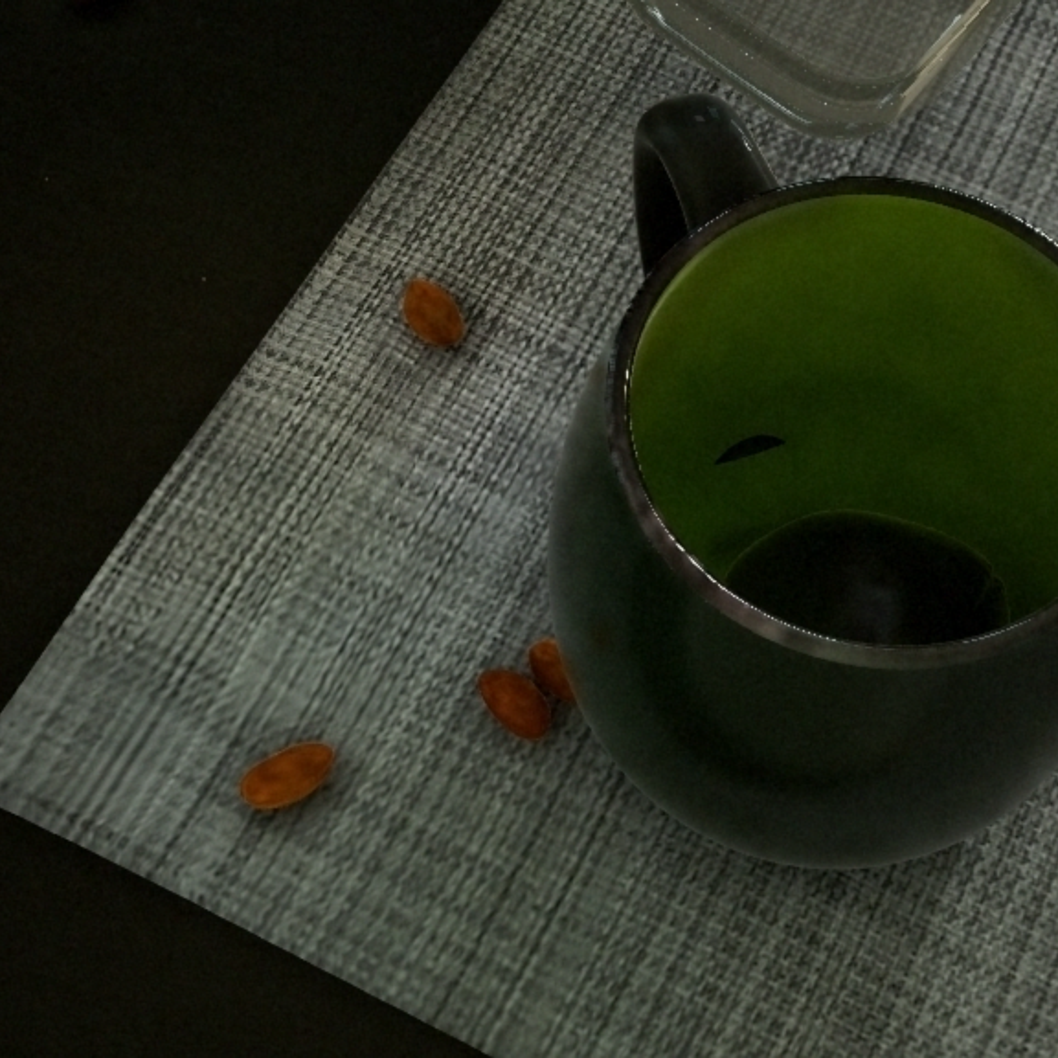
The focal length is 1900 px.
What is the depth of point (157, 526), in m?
0.389
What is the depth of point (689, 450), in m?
0.376
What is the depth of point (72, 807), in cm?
36.2
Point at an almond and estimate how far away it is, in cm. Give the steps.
Position in the image: (515, 689)
Edge pixels: (486, 672), (546, 732)
Size in pixels = √((546 - 486)² + (732 - 672)²) = 85 px
Actual size ≈ 1.7 cm
Distance = focal length × actual size / size in pixels = 1900 × 1.7 / 85 = 38.0 cm
